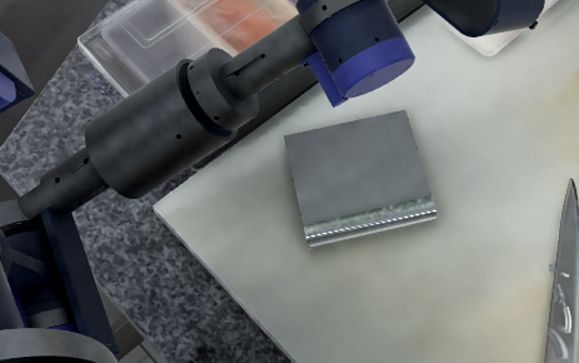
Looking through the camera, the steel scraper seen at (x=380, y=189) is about 1.3 m away.
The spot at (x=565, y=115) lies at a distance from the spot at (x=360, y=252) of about 0.2 m.
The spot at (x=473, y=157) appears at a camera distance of 1.4 m.
